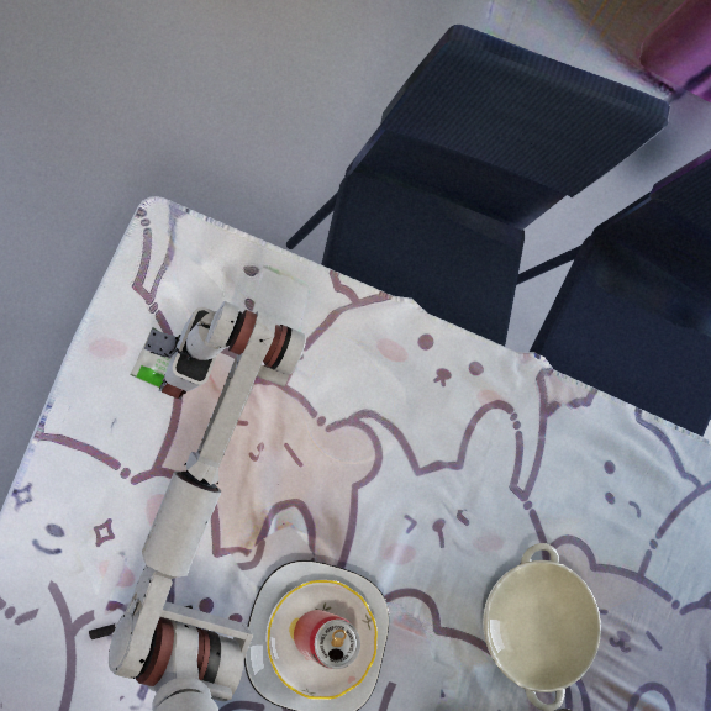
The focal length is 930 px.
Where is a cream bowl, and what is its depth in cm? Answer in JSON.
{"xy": [535, 602], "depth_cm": 132.0}
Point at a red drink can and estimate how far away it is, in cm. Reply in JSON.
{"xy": [314, 635], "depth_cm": 115.1}
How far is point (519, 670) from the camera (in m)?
1.284
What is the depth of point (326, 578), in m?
1.245
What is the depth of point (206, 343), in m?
0.967
